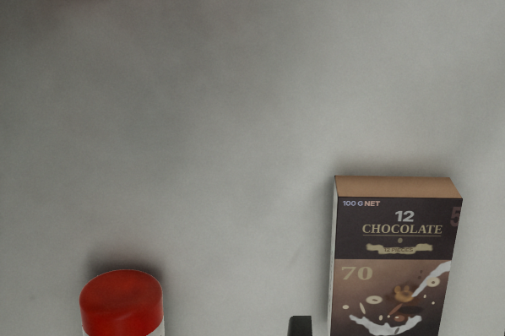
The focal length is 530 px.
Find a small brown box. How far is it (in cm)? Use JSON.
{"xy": [393, 253], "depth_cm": 20.6}
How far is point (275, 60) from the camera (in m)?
0.188
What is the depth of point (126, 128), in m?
0.198
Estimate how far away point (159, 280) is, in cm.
23.1
